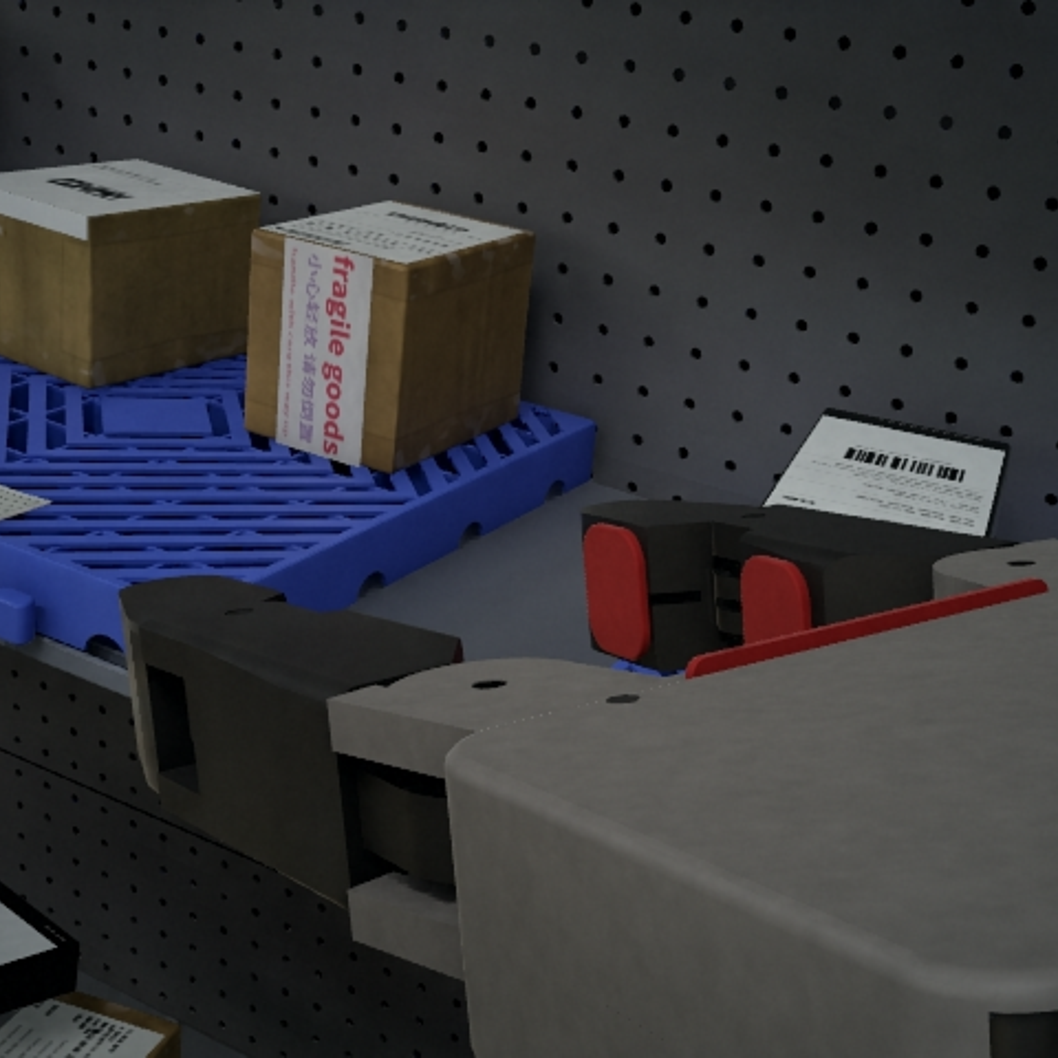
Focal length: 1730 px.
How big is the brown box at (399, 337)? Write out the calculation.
Physical size ≈ 13.2 cm
Edges: (249, 323), (524, 349)
Size in the image = sqrt((524 - 249)^2 + (349 - 323)^2) = 276 px
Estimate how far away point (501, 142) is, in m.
0.826
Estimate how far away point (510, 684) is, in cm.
27.8
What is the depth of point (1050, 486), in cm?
74.5
